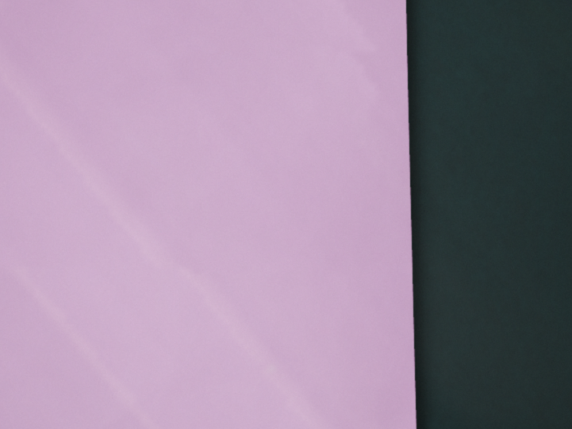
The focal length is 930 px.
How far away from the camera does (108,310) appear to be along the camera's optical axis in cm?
22.5

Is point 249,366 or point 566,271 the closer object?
point 249,366

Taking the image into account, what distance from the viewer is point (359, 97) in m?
0.259

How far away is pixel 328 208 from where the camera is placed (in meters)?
0.250

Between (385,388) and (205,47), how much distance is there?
0.103 meters

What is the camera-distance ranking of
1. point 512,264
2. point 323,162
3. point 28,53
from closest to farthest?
point 28,53 → point 323,162 → point 512,264

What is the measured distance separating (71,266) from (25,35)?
0.188 ft

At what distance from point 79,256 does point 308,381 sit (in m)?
0.067

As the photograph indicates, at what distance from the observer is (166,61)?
0.782 feet

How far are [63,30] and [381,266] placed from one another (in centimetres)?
10.4

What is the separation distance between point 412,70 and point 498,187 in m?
0.044

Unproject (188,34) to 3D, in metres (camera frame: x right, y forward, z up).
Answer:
(-0.025, 0.242, 0.047)

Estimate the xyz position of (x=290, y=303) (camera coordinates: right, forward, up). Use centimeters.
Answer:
(0.1, 24.3, -2.3)

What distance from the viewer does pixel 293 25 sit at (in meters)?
0.254

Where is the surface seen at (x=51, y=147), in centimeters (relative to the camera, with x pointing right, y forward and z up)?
(-5.7, 22.5, 1.6)

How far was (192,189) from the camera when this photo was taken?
0.237 meters

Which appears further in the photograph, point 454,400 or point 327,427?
point 454,400

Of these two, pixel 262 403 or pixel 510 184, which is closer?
pixel 262 403

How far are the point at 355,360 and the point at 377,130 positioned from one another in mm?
64

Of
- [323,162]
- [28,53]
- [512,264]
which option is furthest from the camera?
[512,264]

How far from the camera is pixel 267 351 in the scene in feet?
0.783

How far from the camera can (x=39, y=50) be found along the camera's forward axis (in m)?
0.227

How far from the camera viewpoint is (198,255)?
23.5 centimetres
